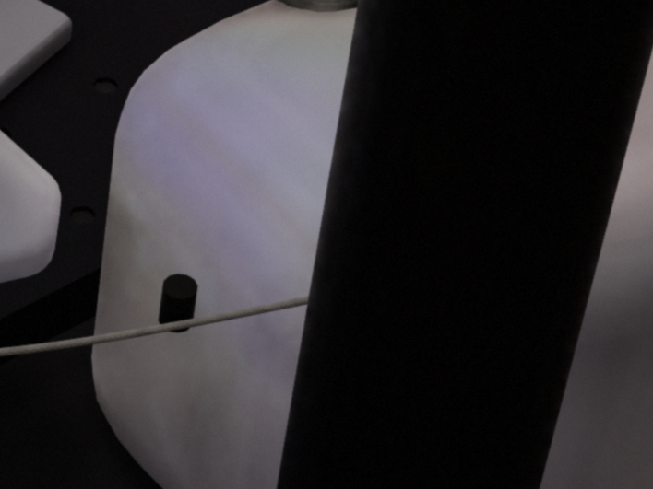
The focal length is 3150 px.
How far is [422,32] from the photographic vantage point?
355mm

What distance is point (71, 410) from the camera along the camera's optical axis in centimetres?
55.6

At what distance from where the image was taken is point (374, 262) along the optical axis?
381mm

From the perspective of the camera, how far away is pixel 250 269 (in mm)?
476

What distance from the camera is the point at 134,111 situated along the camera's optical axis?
0.494m

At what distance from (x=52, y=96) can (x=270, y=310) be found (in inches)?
5.94

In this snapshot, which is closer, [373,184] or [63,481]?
[373,184]

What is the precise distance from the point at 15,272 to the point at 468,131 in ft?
0.381

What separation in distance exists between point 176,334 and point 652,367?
0.075 m

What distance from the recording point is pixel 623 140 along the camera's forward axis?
1.223ft

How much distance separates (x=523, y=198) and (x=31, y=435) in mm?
202

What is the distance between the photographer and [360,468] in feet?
1.327

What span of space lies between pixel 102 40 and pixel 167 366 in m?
0.117

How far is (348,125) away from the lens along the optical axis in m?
0.377

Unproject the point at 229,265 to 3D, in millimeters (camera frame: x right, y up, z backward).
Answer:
(-15, -3, -480)

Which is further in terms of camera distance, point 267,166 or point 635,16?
point 267,166

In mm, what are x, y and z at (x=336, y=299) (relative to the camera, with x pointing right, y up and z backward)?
(1, -7, -392)

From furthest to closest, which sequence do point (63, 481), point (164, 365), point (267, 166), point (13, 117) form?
point (13, 117) > point (63, 481) > point (164, 365) > point (267, 166)

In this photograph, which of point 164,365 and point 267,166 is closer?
point 267,166

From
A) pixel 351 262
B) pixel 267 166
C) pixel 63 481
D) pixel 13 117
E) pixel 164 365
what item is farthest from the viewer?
pixel 13 117

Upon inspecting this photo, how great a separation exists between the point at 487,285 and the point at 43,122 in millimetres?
226

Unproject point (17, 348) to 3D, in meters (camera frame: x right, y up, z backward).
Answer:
(-0.044, -0.015, -0.446)

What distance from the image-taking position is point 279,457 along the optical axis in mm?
492
